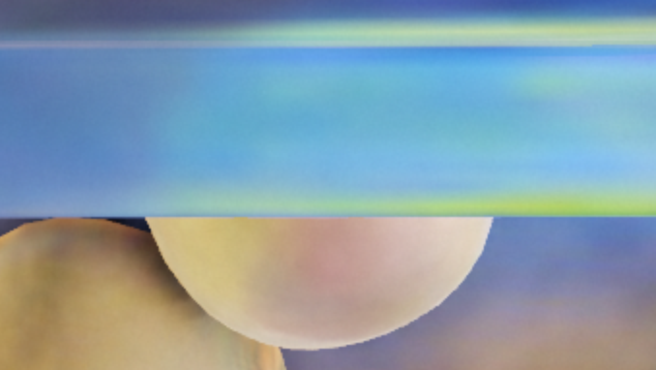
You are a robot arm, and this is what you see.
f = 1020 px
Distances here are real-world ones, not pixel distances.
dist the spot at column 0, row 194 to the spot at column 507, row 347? ~114 mm.
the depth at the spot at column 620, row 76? ~89 mm.
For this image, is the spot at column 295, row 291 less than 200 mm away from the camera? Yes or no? Yes.
